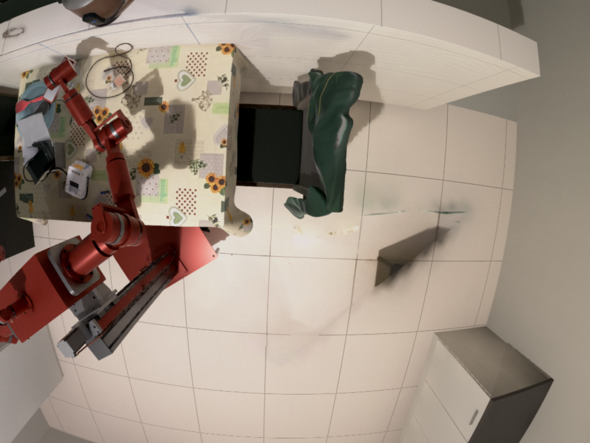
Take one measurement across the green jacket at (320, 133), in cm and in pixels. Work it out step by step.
Actual span ≈ 45.6 cm
Opposite edges: (309, 215), (329, 72)
Apparent span = √((329 − 309)² + (215 − 72)²) = 144 px
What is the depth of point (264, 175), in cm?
136.9
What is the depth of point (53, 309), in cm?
61.7
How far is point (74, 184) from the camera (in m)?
0.962
